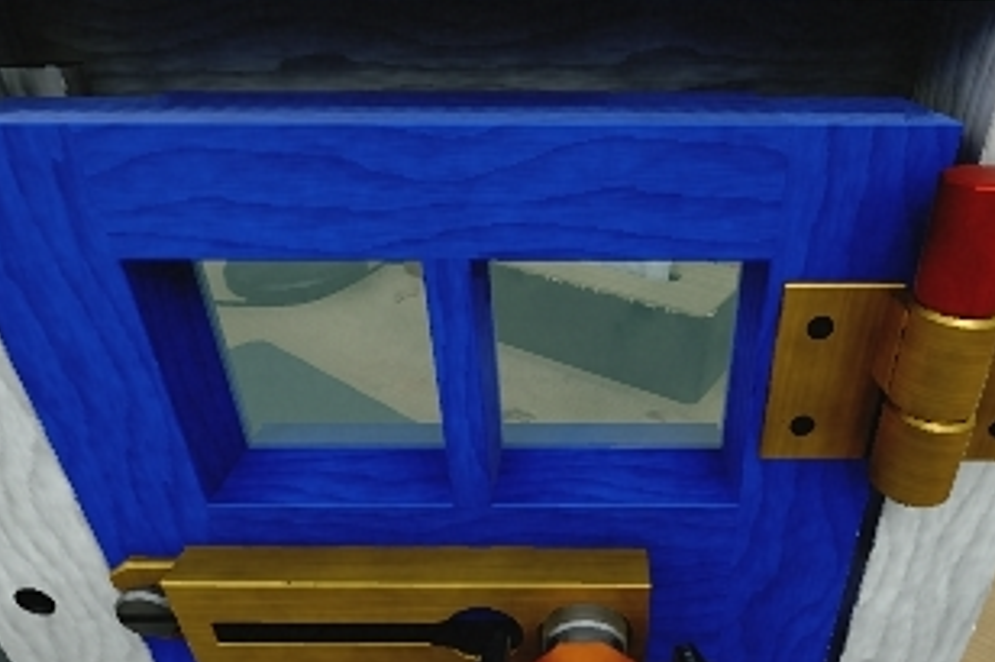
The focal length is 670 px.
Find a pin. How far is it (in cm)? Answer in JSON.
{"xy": [986, 250], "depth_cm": 9.4}
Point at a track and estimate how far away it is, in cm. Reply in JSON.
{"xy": [311, 611], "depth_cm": 13.5}
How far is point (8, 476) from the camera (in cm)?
13.7
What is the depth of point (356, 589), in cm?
13.2
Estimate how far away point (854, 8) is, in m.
0.119
